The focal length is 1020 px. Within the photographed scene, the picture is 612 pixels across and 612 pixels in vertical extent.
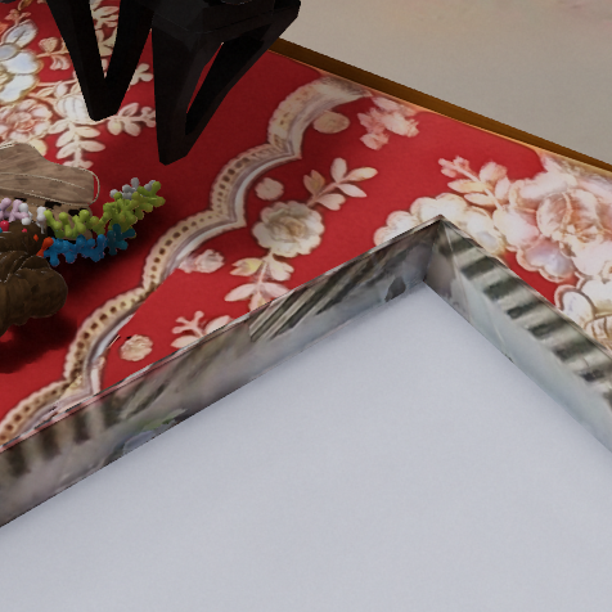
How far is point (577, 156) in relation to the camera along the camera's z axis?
1.617ft

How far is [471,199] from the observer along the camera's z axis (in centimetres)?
46.8

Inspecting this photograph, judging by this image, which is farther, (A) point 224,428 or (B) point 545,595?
(A) point 224,428

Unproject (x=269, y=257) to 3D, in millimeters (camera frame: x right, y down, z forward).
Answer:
(-16, -21, 435)

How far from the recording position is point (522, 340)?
396 mm

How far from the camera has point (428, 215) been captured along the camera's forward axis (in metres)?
0.459

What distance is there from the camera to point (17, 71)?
501 millimetres

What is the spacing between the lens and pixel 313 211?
0.455m

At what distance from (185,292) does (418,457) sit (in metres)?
0.117

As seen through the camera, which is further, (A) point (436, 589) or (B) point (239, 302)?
(B) point (239, 302)

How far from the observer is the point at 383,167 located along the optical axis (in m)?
0.477

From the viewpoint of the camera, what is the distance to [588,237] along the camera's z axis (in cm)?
45.8

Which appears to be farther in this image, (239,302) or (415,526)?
(239,302)

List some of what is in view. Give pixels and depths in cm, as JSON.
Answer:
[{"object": "multicolour knobbly bracelet", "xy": [145, 202], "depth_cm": 43.3}]

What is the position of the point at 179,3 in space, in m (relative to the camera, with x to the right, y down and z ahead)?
(-0.043, -0.102, 0.337)

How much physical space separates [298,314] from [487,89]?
1517 mm

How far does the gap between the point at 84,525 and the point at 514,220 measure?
0.768 ft

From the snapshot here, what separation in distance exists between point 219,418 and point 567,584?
0.133m
